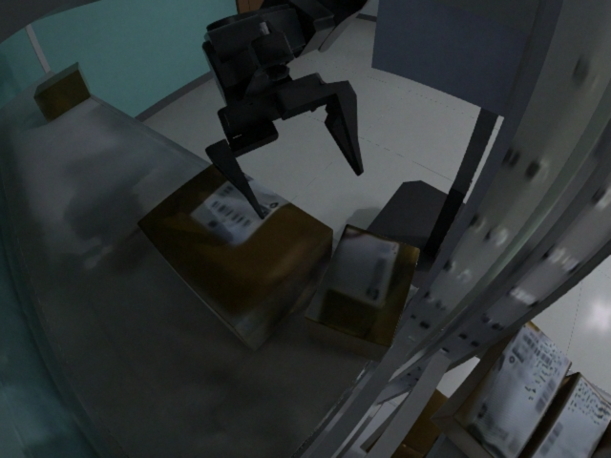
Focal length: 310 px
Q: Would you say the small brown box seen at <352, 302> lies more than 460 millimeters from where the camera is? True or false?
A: false
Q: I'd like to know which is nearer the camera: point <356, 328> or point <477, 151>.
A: Point <356, 328> sits closer.
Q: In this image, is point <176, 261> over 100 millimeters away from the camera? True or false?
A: true
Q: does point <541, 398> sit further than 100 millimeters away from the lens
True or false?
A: true
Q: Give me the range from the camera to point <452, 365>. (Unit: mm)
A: Roughly 393 millimeters.
